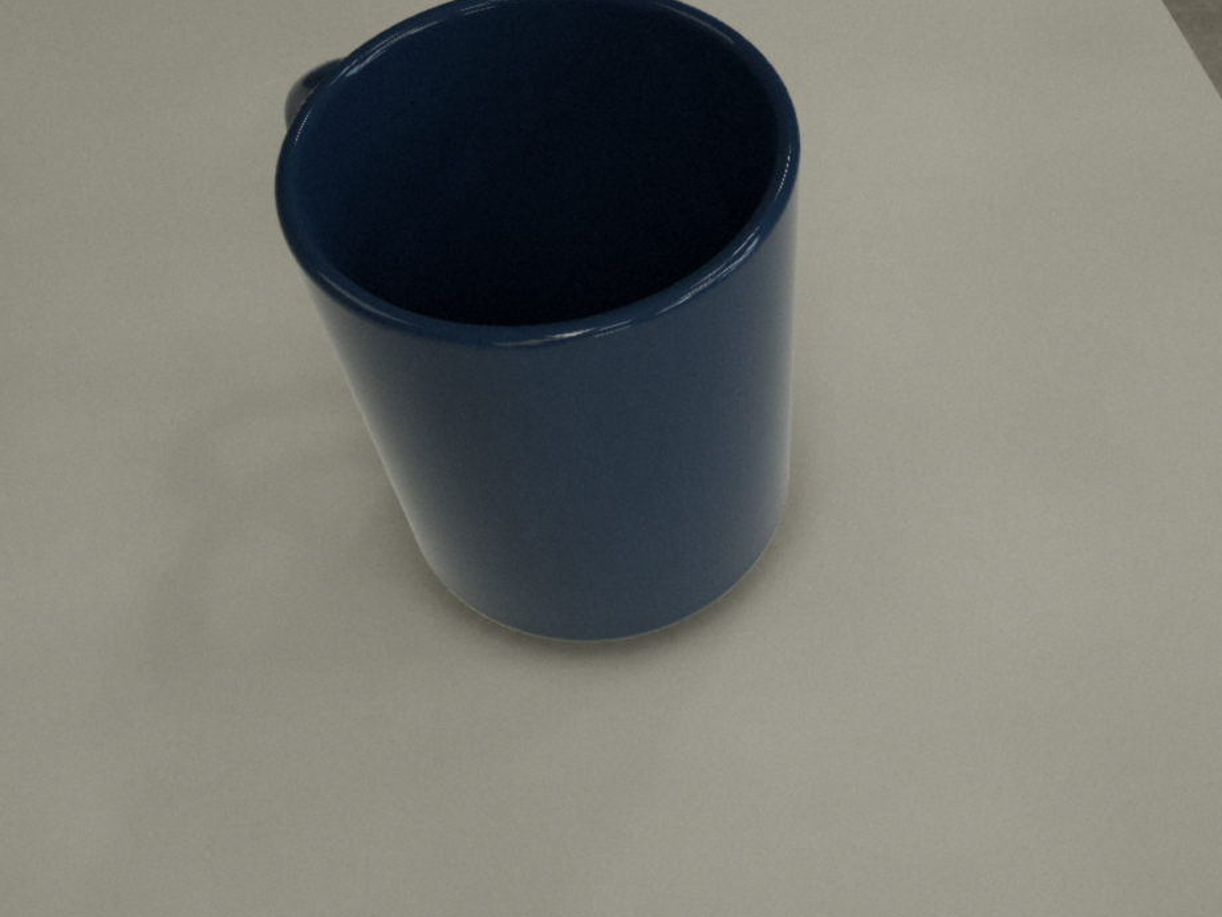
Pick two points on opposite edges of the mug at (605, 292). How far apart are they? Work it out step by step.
Actual span ≈ 7.4 cm
Endpoints: (355, 402), (798, 208)
Span in the image = sqrt((798 - 355)^2 + (402 - 208)^2) = 484 px
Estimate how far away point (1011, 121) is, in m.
0.33
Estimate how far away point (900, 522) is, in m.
0.26
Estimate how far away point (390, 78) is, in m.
0.21
